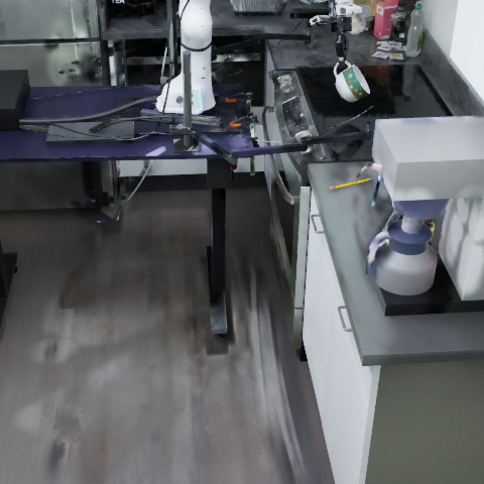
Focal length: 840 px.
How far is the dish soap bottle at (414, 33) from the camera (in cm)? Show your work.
True size ≈ 19.3 cm
Edges: (412, 56), (418, 10)
Apparent size = √((418 − 412)² + (56 − 10)²) = 46 px
Distance = focal length × true size ÷ apparent size = 840 × 19.3 ÷ 46 = 352.4 cm
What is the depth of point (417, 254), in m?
2.14
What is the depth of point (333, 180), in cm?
273.5
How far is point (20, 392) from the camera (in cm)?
323.9
